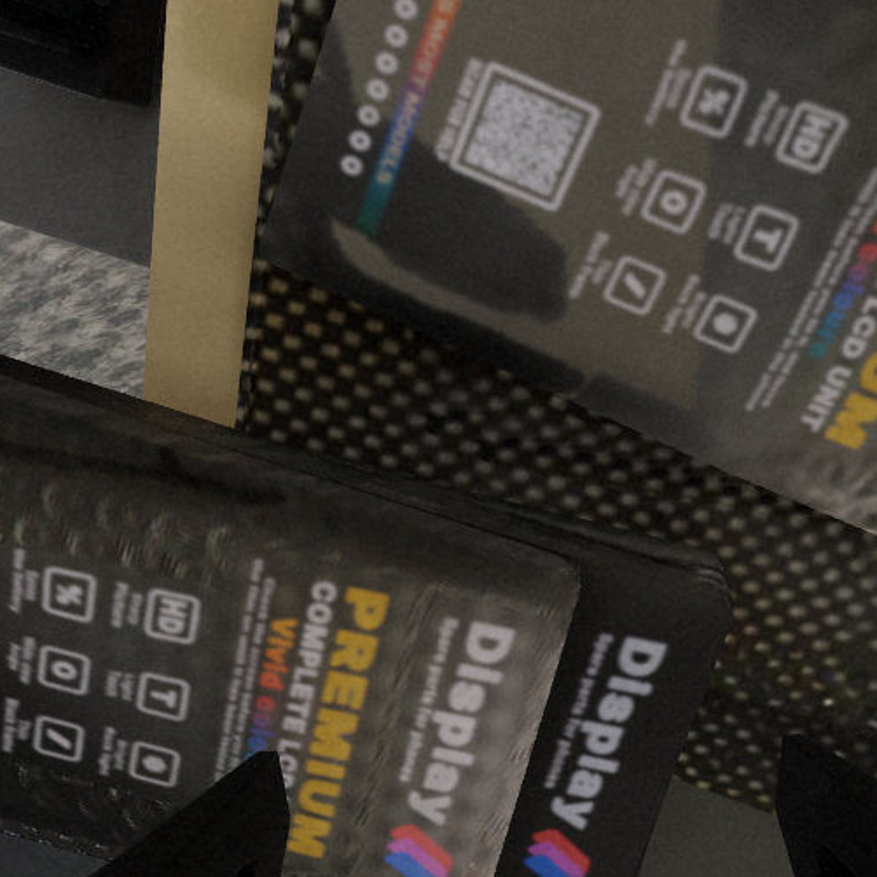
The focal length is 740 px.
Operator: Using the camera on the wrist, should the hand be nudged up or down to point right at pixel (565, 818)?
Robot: down
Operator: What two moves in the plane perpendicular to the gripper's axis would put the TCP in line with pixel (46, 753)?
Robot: left 0.107m, down 0.038m
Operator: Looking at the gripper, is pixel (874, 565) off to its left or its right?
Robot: right
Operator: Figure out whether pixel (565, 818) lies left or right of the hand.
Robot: right
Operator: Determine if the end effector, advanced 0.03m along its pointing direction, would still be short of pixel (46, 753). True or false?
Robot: true
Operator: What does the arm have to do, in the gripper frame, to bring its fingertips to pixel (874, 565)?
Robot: right 0.094m, down 0.011m, forward 0.085m
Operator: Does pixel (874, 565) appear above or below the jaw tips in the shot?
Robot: above
